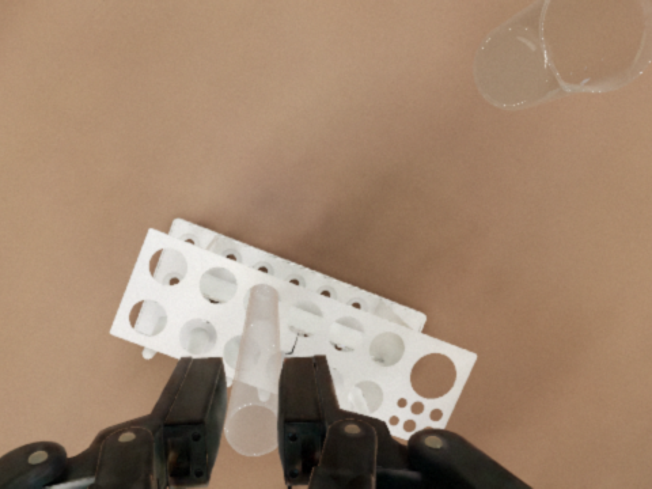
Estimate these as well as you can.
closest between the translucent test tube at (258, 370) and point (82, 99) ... The translucent test tube at (258, 370)
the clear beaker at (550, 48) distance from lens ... 38.6 cm
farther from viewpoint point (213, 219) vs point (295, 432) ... Point (213, 219)
